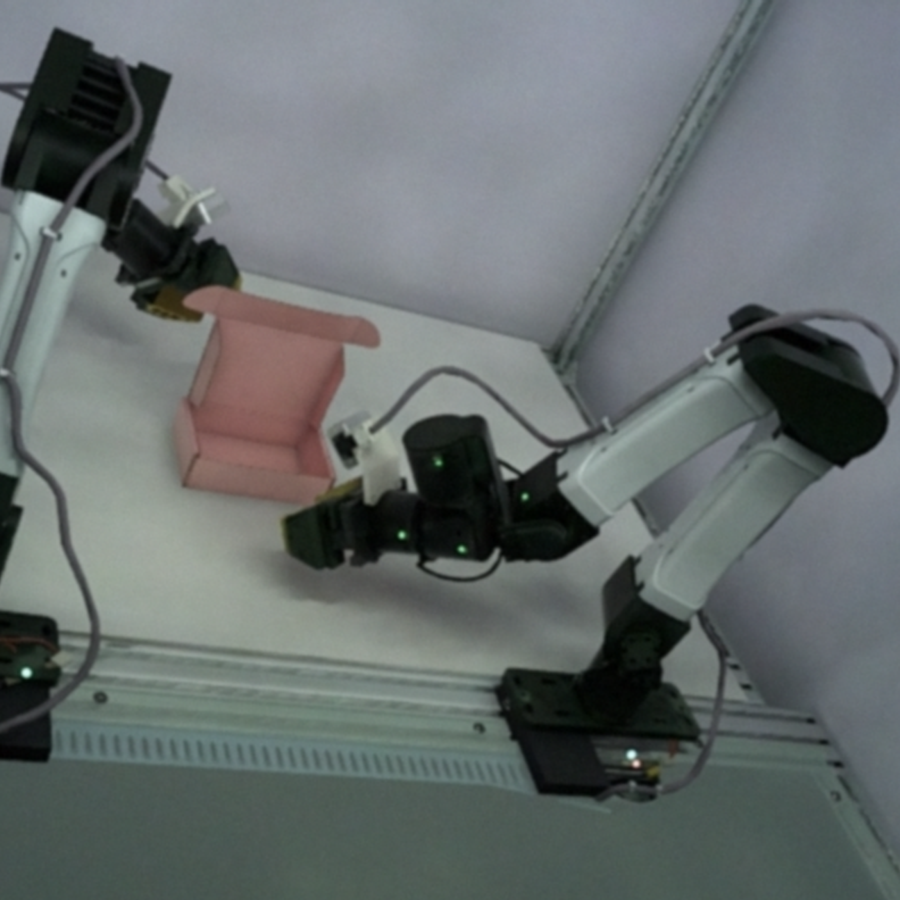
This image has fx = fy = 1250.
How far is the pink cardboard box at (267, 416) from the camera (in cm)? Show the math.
Physical size ≈ 19.6 cm
Edges: (255, 498), (284, 303)
Apparent size = √((284 - 255)² + (498 - 303)²) = 197 px
Distance from the camera = focal length · physical size / apparent size = 1250 · 19.6 / 197 = 124.4 cm
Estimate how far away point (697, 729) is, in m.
1.205
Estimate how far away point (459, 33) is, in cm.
155.2
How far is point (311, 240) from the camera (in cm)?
169.0
